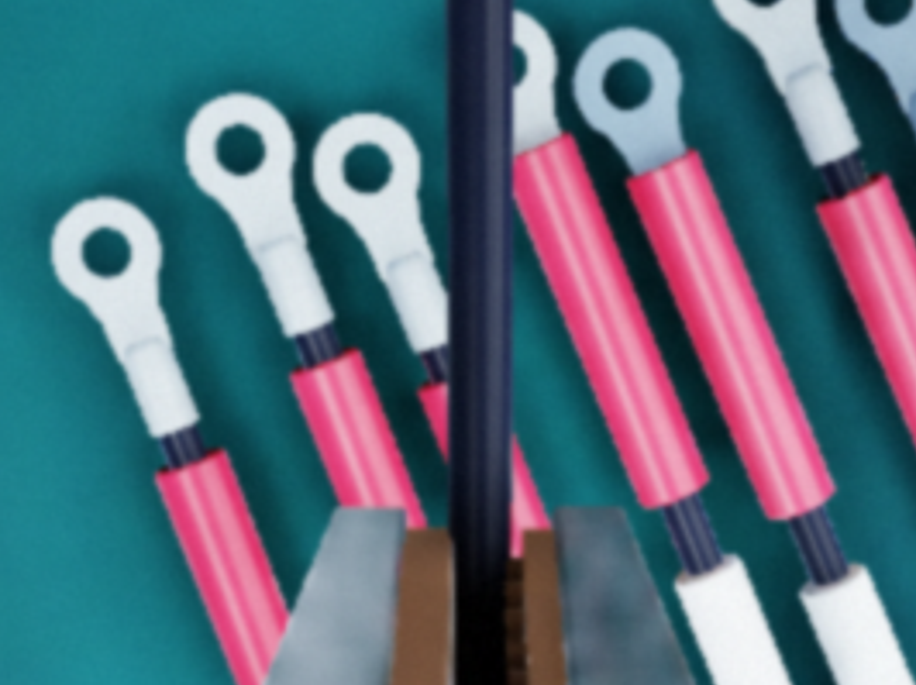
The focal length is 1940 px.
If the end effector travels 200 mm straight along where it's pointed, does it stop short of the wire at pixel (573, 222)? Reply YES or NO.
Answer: NO
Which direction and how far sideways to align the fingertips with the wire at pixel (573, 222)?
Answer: 9 mm right
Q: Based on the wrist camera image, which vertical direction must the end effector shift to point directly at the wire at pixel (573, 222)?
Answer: up
